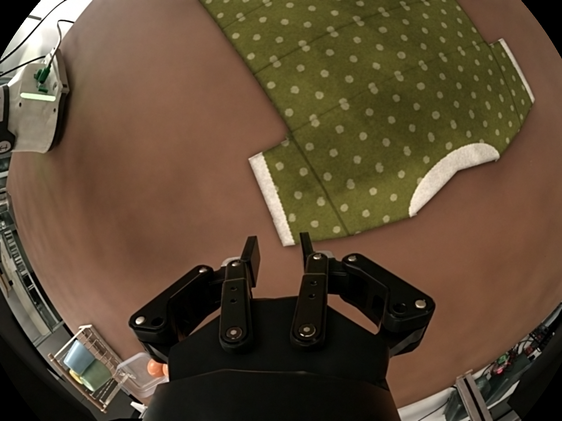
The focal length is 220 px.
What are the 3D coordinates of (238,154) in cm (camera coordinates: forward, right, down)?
(23.3, -4.6, -6.2)

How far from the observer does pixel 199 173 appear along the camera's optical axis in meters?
0.245

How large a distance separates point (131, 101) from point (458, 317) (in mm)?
607

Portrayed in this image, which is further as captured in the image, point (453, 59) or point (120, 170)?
point (120, 170)

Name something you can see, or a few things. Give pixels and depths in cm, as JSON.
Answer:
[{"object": "blue cup", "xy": [81, 355], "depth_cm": 31.9}, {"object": "green cup", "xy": [99, 371], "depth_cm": 33.9}, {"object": "cup rack", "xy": [100, 352], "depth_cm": 46.5}]

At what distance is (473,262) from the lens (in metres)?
0.227

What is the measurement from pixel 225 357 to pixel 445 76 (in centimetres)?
31.1

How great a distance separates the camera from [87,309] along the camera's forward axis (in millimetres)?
395

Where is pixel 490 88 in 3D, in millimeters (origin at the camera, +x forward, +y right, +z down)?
(157, 269, -157)

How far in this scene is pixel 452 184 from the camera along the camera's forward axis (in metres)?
0.207

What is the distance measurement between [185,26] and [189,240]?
0.946 ft

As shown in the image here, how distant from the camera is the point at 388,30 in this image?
166 millimetres

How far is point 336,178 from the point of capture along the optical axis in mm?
222

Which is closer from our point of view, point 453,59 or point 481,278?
point 453,59

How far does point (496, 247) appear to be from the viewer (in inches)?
8.49

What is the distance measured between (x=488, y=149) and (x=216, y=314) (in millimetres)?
448

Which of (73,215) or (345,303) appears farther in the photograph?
(73,215)

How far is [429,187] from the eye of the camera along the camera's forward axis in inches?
8.21
